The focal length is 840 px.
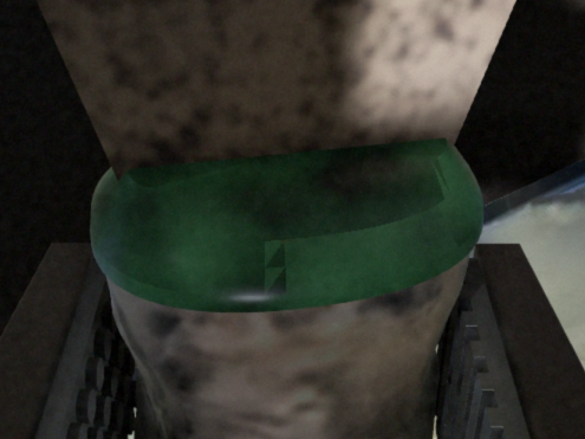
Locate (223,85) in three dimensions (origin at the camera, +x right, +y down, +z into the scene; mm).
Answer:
(-5, -10, 64)

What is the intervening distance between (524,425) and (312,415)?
19mm

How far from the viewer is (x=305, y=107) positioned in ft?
0.219

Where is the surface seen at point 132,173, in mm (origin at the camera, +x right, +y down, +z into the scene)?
(-13, -4, 67)

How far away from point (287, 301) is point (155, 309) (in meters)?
0.011

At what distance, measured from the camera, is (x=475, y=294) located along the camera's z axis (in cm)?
8.4

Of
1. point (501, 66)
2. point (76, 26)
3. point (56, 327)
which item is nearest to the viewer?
point (76, 26)

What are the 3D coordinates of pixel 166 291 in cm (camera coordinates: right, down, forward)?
(-1.0, 0.6, 6.5)

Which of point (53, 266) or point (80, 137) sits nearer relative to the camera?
point (53, 266)

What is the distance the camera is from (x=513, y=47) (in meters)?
0.123

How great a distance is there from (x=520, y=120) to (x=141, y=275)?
0.085 meters

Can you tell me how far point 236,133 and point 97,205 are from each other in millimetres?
14

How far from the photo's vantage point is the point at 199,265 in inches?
2.56

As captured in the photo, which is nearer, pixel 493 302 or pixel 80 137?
pixel 493 302

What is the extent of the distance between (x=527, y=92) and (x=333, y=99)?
0.071 m

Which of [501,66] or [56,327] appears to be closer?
[56,327]

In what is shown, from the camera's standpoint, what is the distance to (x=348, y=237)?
6.6 cm

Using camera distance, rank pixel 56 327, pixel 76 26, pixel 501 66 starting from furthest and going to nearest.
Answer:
pixel 501 66
pixel 56 327
pixel 76 26

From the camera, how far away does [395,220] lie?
0.219 ft

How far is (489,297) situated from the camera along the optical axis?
0.083 metres

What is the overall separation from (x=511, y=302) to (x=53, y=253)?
4.7cm

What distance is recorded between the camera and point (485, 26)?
0.064m

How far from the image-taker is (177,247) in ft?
0.213
